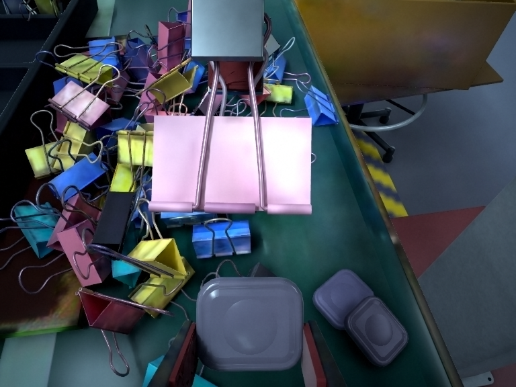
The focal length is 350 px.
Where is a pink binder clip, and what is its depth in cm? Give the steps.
Position in the image: (240, 161)
Edges: (153, 128), (311, 131)
Span in the image = sqrt((311 - 153)^2 + (131 - 128)^2) = 158 px
Actual span: about 5.2 cm
Distance = focal length * actual span / span in the image = 350 * 5.2 / 158 = 11.5 cm
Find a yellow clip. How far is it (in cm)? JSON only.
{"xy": [166, 254], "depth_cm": 28.3}
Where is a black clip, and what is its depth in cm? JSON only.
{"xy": [115, 216], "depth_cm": 29.6}
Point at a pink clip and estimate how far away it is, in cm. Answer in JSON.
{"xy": [99, 269], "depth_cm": 30.4}
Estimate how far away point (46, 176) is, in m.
0.378
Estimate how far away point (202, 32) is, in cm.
10.9
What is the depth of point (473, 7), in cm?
81.7
